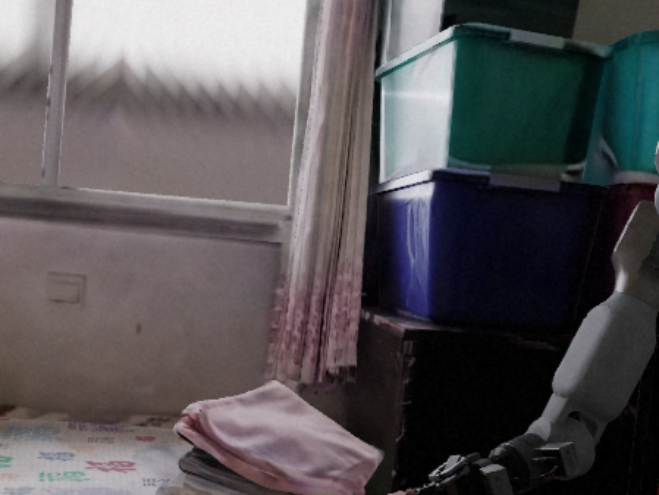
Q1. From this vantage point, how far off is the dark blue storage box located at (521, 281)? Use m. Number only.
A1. 1.72

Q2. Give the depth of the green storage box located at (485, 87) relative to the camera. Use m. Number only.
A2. 1.68

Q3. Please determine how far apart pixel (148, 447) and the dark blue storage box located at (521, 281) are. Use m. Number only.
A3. 0.86

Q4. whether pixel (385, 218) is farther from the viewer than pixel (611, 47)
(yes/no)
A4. yes

